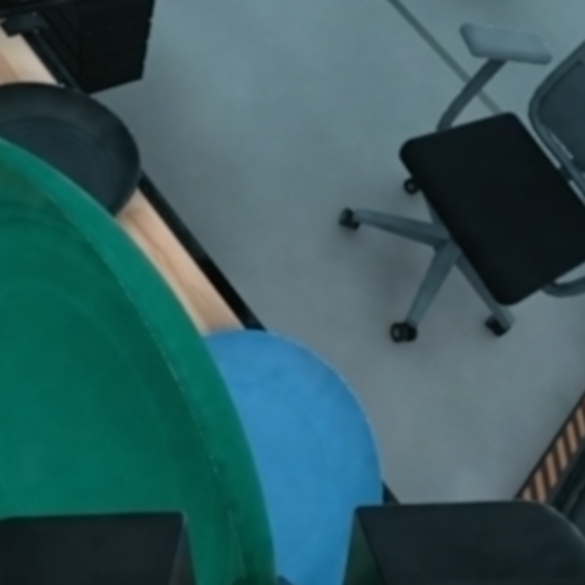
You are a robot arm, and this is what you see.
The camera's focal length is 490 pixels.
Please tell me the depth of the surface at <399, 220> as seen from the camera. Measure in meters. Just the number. 1.62
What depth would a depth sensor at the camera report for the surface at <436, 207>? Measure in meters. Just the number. 1.26
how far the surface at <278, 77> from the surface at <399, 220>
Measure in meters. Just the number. 0.76
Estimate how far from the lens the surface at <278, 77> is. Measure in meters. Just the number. 1.86
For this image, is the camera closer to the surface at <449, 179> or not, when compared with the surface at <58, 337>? nope
